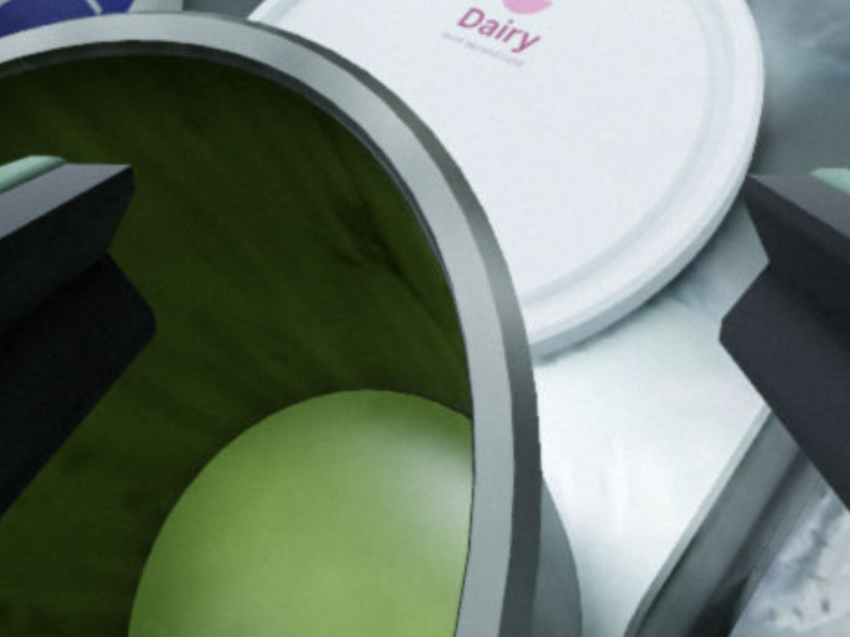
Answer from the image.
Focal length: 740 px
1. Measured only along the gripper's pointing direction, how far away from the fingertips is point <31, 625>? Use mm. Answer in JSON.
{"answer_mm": 81}
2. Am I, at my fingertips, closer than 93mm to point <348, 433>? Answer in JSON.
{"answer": false}
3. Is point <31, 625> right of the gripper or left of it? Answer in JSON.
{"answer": "left"}
